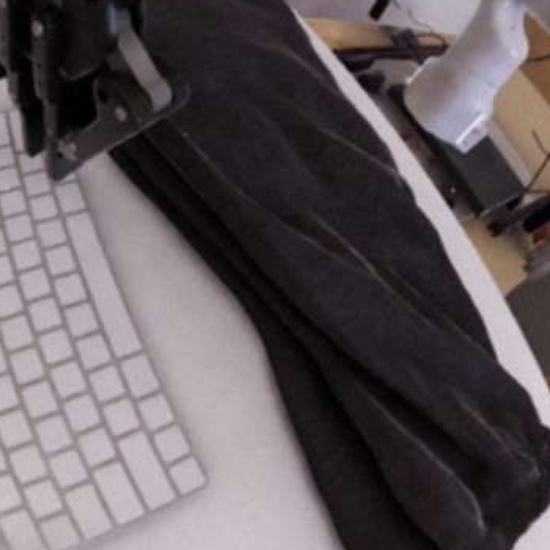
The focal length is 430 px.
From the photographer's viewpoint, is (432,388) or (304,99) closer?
(432,388)

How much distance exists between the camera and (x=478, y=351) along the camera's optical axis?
25.8 cm

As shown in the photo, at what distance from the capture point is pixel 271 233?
22.8 cm

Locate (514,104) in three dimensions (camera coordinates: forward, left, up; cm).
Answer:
(110.1, -74.2, 50.8)

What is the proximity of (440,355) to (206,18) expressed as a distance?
327mm

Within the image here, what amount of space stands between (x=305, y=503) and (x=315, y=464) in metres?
0.026

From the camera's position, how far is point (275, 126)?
29.2cm

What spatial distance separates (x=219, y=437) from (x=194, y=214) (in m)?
0.131

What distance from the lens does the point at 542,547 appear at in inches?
10.80

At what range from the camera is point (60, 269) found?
8.70 inches

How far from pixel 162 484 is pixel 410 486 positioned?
0.429 feet

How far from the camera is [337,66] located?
427 mm

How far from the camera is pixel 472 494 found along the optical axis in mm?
222

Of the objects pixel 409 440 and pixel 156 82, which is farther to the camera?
pixel 409 440

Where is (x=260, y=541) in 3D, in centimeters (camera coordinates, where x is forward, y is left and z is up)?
(20.8, 0.6, -14.9)

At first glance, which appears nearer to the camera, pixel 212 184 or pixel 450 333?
pixel 212 184

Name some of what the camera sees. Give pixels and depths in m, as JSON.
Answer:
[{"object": "black trousers", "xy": [384, 451], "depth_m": 0.213}, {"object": "white keyboard", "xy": [65, 425], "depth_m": 0.189}]

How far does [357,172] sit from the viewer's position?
0.956 ft
